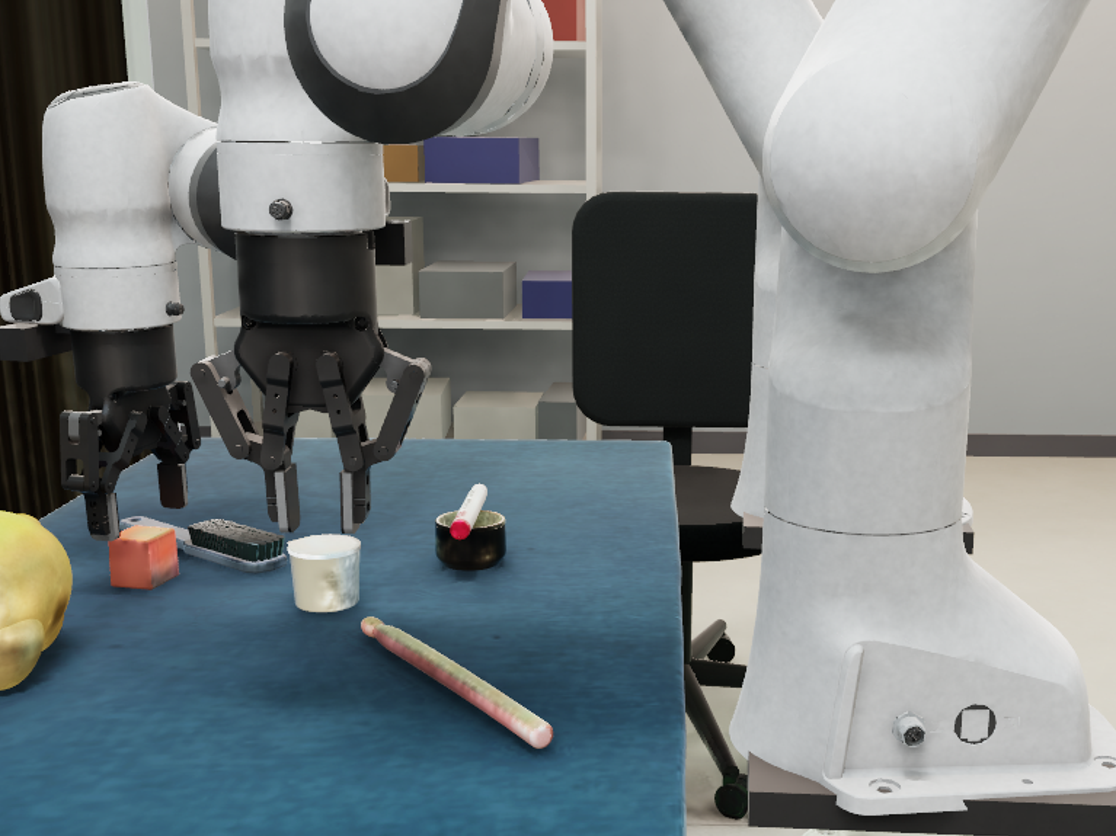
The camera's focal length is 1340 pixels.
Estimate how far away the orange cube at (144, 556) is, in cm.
102.5
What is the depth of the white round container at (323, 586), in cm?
100.0
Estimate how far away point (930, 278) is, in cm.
73.0
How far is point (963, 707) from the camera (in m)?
0.717
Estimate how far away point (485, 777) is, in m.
0.764
